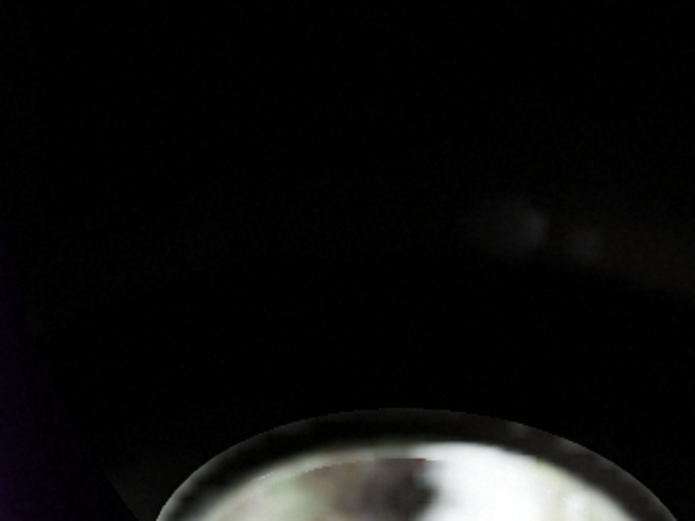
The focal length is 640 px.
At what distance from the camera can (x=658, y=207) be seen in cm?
7.6

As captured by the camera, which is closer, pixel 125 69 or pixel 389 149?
pixel 125 69

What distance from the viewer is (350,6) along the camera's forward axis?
3.18 inches

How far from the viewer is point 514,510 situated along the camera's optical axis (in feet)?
0.286

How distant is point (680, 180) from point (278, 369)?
0.058m

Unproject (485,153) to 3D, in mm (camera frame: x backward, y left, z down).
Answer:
(-87, -19, -15)

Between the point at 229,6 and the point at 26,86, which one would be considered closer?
the point at 26,86

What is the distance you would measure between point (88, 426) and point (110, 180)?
2.6cm

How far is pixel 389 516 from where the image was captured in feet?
0.306

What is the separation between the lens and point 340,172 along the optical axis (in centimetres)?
8.7

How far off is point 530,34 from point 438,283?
0.037 meters

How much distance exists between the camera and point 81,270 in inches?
2.48

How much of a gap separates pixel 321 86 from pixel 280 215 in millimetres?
18

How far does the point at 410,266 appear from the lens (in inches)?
3.64

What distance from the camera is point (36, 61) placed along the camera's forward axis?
0.051m

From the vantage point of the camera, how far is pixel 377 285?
9.1 cm

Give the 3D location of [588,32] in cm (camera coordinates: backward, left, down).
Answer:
(-7.7, -3.3, -2.9)

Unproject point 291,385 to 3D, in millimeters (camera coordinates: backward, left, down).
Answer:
(-84, 7, 17)

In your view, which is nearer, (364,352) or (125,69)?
(125,69)

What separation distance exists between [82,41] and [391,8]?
0.140ft

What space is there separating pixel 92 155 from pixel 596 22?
65 mm
